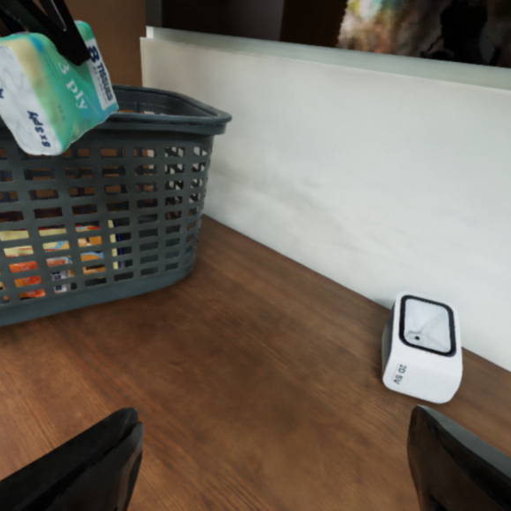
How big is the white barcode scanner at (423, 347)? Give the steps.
Real size ≈ 14.0 cm
Opposite edges: (412, 396), (436, 298)
Size in pixels = √((436 − 412)² + (396 − 298)²) = 101 px
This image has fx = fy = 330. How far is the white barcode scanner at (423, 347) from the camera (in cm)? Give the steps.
Depth = focal length × real size / size in pixels = 330 × 14.0 / 101 = 45.7 cm
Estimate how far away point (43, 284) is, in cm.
41.7
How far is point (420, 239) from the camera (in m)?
0.520
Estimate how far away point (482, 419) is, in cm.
41.9
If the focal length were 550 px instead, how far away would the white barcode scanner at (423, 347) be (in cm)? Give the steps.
Depth = focal length × real size / size in pixels = 550 × 14.0 / 101 = 76.2 cm
